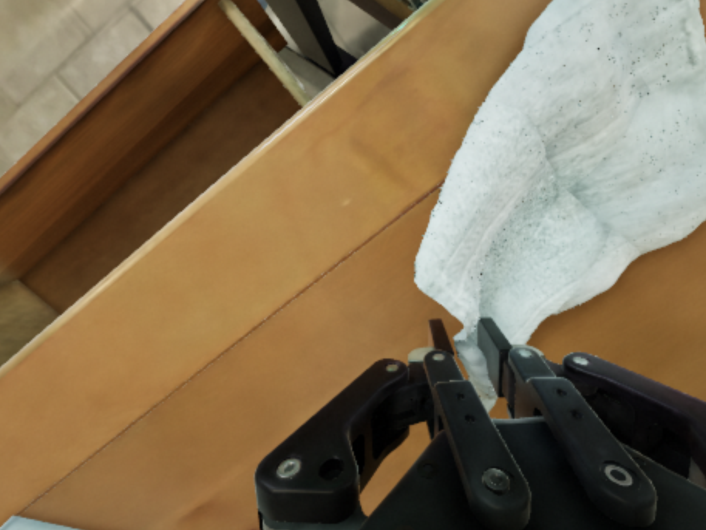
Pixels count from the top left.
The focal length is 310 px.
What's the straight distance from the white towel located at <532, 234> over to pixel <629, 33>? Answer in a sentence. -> I get 11.7 cm.
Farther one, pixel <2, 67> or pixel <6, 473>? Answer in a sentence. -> Pixel <2, 67> is further.
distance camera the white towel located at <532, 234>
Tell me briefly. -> Somewhere near 17.0 cm.
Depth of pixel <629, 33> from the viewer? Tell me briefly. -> Somewhere near 13.6 cm.
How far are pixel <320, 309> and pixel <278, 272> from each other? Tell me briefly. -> Roughly 3.7 cm.
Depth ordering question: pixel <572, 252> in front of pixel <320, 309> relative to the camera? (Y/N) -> Y.
